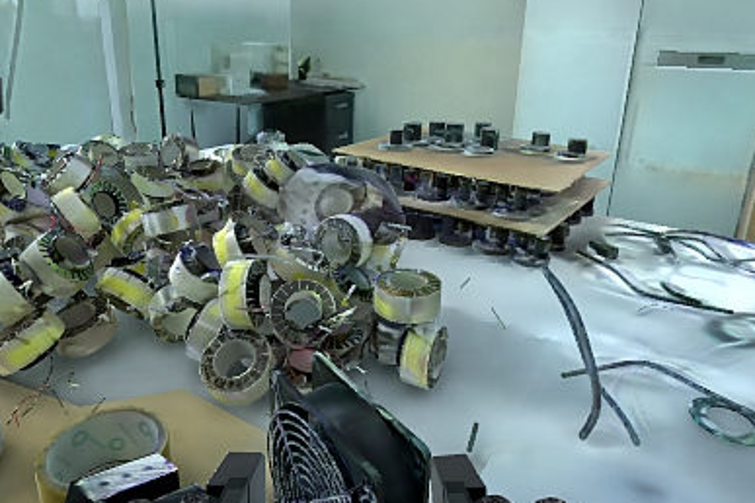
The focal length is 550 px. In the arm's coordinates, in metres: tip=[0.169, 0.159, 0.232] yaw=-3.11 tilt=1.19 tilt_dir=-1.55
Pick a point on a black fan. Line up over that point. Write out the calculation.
Black fan: pixel (373, 474)
Where the gripper would land: below the image
Offset right in the image ≈ 0.014 m
Offset up in the image ≈ 0.128 m
Image right, in the arm's axes = (cos(yaw), sin(yaw)) = (cos(-3.11), sin(-3.11)) = (-1.000, -0.032)
Image up, in the arm's axes = (-sin(yaw), cos(yaw)) = (0.032, -1.000)
Move = offset right × image right + offset up × image up = 0.014 × (-1.000, -0.032) + 0.128 × (0.032, -1.000) = (-0.010, -0.128) m
New position = tip + move = (0.169, 0.159) + (-0.010, -0.128) = (0.159, 0.031) m
Distance to move = √((-0.010)² + (-0.128)²) = 0.128 m
Lined up to begin with (within 0.02 m)? 0.128 ≥ 0.02, so no
